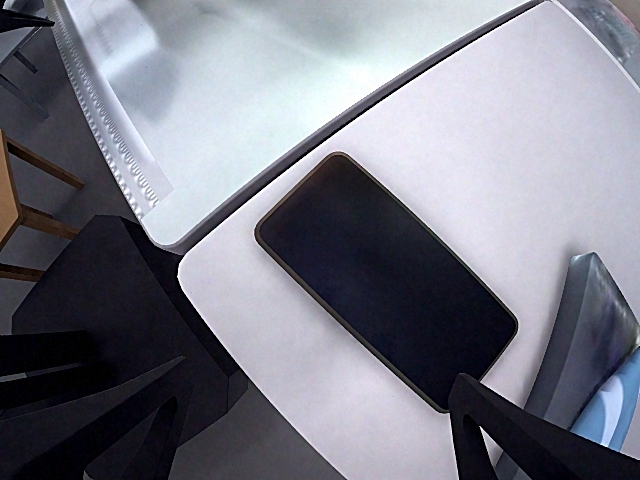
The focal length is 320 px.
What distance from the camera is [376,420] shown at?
0.556 ft

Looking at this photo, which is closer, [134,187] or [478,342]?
[478,342]

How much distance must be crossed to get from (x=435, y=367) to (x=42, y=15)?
1588 millimetres

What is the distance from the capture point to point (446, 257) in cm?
17.8

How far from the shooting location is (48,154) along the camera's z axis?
103.1 cm

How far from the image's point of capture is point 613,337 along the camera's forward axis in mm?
149

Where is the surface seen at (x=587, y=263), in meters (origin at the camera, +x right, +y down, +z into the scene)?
(0.179, 0.016, 0.162)

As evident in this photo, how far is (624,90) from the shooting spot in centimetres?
21.7

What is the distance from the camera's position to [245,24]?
224 mm

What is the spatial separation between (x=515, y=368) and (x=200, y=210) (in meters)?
0.230

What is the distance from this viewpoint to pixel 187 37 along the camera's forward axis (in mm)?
223

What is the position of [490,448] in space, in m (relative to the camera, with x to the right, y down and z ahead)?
(0.114, 0.140, 0.163)

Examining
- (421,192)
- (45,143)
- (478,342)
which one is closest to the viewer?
(478,342)

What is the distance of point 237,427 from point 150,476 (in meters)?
0.946

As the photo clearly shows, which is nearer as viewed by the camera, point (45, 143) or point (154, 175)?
point (154, 175)

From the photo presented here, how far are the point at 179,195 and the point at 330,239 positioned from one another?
0.103 meters

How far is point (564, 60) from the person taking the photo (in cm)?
22.0
